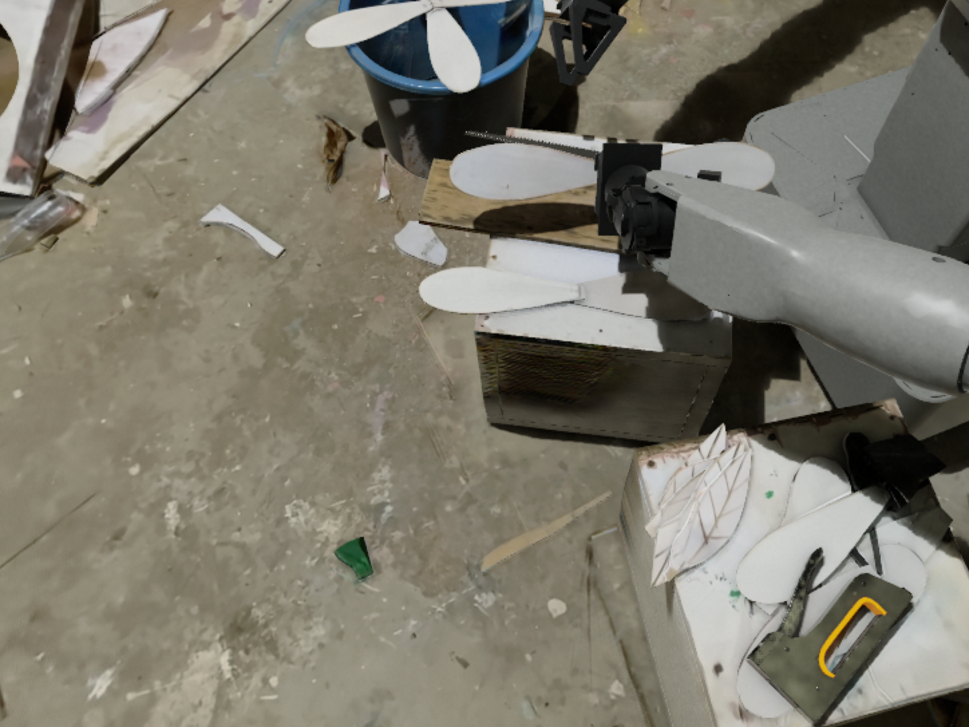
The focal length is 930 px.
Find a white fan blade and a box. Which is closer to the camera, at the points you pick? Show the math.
White fan blade: at (523, 164), depth ≈ 109.2 cm
Box: at (644, 395), depth ≈ 123.5 cm
Compare the depths: 109.2 < 123.5
Closer: white fan blade
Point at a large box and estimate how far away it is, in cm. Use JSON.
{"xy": [691, 663], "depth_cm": 99.8}
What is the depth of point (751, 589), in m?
0.98
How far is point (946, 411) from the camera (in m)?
1.24
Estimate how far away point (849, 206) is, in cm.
131.4
